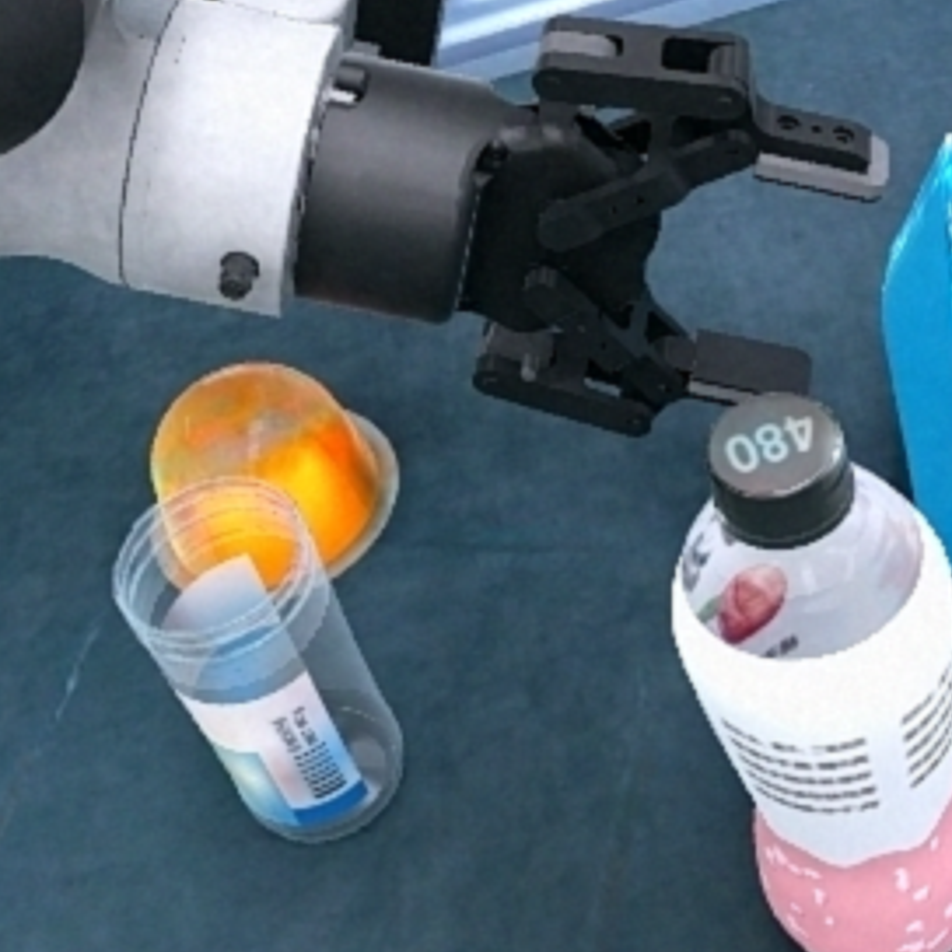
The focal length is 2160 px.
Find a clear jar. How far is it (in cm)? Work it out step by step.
Location: (306, 677)
Edge pixels: (182, 702), (345, 620)
Size in pixels = sqrt((345 - 182)**2 + (702 - 620)**2) = 182 px
True size ~ 5.1 cm
Depth = focal length * true size / size in pixels = 2160 * 5.1 / 182 = 60.5 cm
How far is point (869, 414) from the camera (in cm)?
74.6
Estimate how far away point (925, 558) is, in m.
0.49
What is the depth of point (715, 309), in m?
0.80
